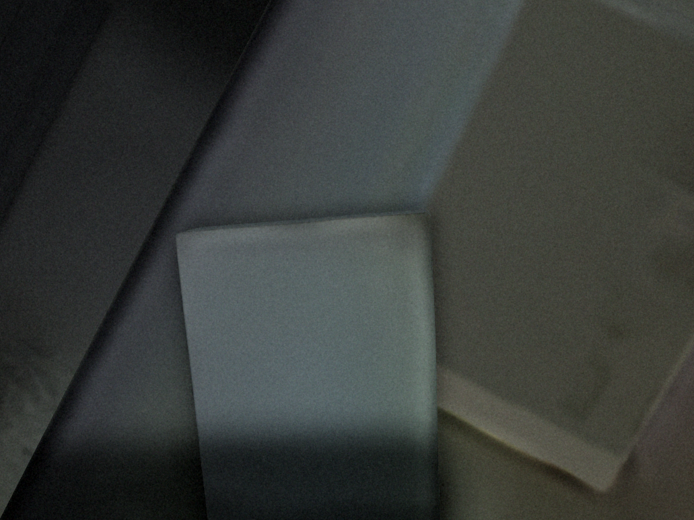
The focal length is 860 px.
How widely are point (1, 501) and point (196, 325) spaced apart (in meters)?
1.13

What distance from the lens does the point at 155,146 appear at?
110.8 cm

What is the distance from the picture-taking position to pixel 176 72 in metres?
1.10

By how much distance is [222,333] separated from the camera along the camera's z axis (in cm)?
17.5

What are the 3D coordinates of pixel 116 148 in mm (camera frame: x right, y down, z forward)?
(-295, -143, 1112)

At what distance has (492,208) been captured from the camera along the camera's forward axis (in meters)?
0.19

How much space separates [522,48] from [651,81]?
0.092ft

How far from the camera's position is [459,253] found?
0.19 metres

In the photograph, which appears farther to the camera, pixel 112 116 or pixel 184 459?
pixel 112 116

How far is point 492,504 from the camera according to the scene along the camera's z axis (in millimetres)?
192

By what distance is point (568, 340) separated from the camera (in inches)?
7.37

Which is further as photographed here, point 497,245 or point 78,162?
point 78,162

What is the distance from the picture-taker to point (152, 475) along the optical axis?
19.8 centimetres

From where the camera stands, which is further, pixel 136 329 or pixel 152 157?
pixel 152 157

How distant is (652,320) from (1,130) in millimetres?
951

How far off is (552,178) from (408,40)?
43 mm

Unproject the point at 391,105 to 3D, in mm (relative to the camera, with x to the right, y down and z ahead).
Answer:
(10, -33, 185)

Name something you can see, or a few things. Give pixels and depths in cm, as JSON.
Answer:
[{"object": "block", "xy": [291, 423], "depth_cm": 17.5}]
